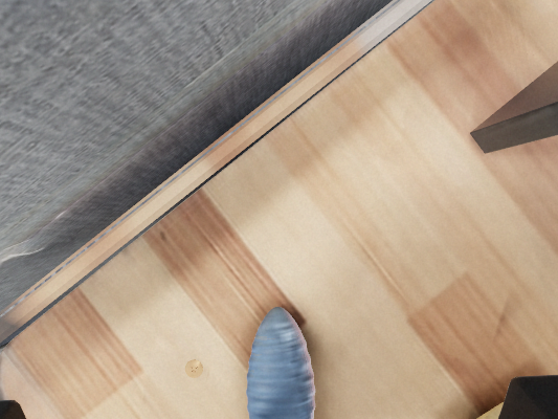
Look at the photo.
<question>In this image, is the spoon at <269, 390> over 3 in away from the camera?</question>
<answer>yes</answer>
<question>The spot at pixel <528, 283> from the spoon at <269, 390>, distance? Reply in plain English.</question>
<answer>The actual distance between the spot at pixel <528, 283> and the spoon at <269, 390> is close to 10.7 cm.</answer>
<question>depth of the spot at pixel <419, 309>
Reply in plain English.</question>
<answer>The depth of the spot at pixel <419, 309> is 17.6 cm.</answer>
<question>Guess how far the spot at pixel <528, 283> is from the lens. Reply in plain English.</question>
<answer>From the lens, the spot at pixel <528, 283> is about 17.7 cm away.</answer>
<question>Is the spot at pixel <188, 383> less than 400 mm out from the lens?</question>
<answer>yes</answer>
